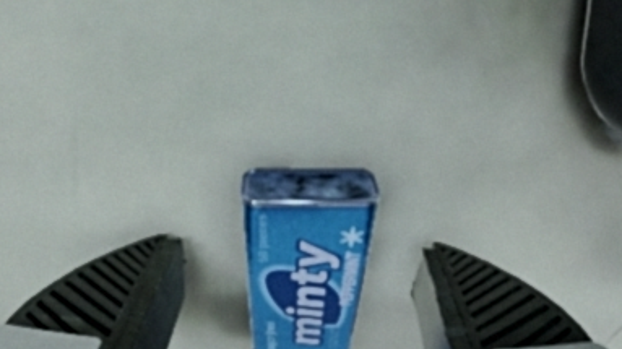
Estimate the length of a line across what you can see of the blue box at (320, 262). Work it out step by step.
Real size ~ 3.8 cm
Endpoints: (245, 262), (367, 262)
Size in pixels = 367 - 245 = 122 px
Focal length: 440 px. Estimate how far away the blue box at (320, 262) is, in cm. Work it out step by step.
Depth = focal length * real size / size in pixels = 440 * 3.8 / 122 = 13.7 cm
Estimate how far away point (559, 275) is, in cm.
16.5
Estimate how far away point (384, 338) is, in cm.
18.3
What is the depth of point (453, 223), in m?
0.146
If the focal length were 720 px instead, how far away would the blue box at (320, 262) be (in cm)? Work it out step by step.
Depth = focal length * real size / size in pixels = 720 * 3.8 / 122 = 22.4 cm
